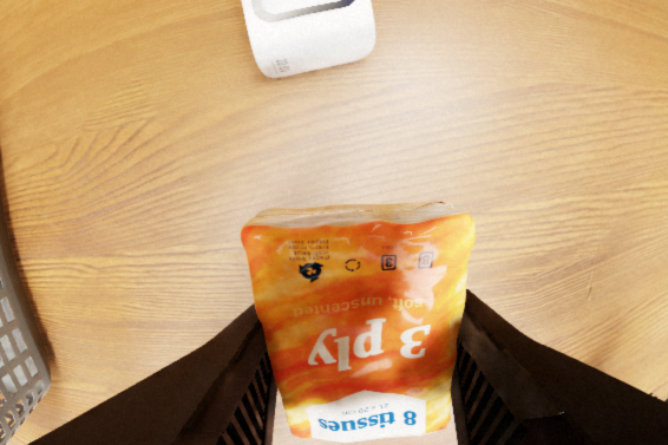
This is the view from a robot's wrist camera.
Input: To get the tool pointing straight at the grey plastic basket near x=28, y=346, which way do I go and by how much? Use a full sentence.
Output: In the plane normal to the approach direction, the tool must move to align with the grey plastic basket by 15.1 inches left and 6.7 inches down.
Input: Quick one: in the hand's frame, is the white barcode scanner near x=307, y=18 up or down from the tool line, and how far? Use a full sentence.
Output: From the hand camera's perspective, the white barcode scanner near x=307, y=18 is offset from the gripper centerline by 3.8 inches up.
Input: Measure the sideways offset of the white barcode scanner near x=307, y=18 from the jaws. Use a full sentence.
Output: The side offset from the fingertips to the white barcode scanner near x=307, y=18 works out to 1.3 inches left.
